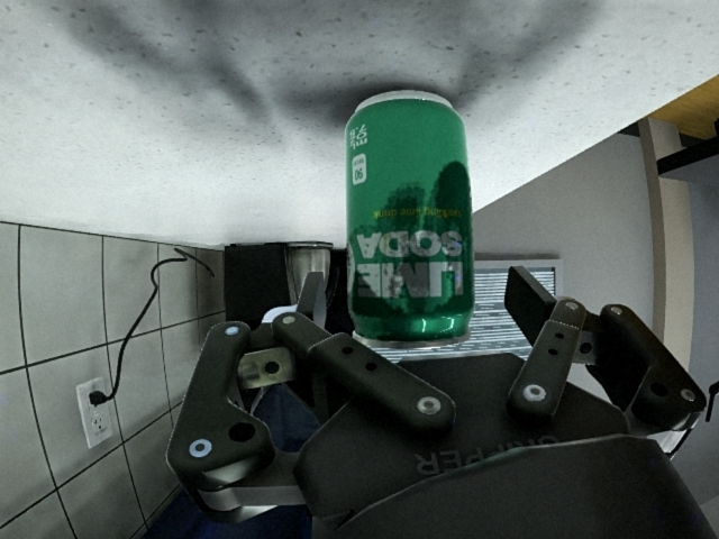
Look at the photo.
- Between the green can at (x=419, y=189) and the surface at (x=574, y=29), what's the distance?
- ~3.2 in
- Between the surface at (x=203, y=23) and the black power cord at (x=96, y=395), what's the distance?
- ~24.6 in
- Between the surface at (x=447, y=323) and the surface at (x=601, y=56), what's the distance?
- ~4.7 in
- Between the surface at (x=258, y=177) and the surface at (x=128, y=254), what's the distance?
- ~20.8 in
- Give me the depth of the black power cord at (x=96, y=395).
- I'd estimate 18.8 in.
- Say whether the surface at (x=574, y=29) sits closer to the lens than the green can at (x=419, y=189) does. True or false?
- True
